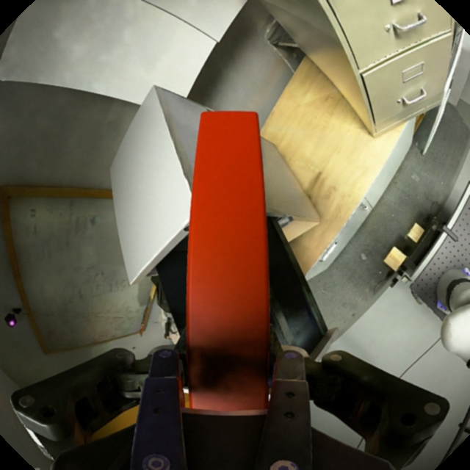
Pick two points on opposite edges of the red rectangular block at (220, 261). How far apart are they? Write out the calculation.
True span ≈ 3.9 cm
Opposite edges: (187, 261), (268, 261)
Span in pixels = 268 - 187 = 81 px
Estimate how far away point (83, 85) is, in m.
0.446
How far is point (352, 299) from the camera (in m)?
1.533
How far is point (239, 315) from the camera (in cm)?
9.3
